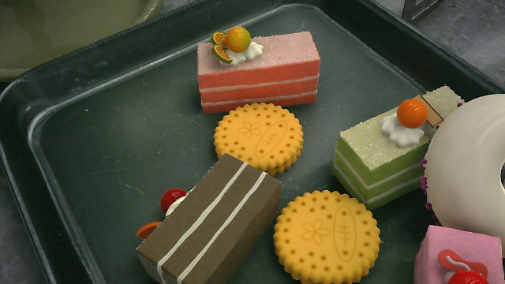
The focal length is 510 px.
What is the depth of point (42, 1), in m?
0.39
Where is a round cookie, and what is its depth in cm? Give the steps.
Location: (344, 251)
Opposite edges: (273, 237), (378, 237)
Span in the image = 378 - 273 = 105 px
Real span ≈ 4.7 cm
Depth = focal length · real span / span in the image = 510 · 4.7 / 105 = 22.8 cm
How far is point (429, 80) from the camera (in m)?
0.30
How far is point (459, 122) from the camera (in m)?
0.21
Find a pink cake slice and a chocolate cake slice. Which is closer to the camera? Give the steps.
Pink cake slice: at (294, 67), depth ≈ 27.8 cm
Chocolate cake slice: at (244, 211), depth ≈ 22.6 cm
Comparison: 22.6 < 27.8
Closer: chocolate cake slice
